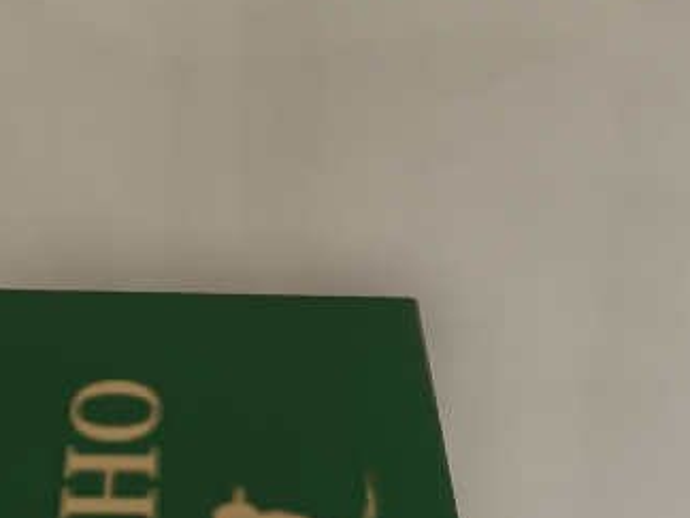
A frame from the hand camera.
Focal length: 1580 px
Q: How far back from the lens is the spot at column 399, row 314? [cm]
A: 10.8
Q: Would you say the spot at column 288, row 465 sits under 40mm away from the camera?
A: no
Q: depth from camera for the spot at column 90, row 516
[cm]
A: 9.0
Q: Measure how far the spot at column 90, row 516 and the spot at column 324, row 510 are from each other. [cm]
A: 1.3
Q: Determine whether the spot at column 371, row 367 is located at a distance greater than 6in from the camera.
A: no
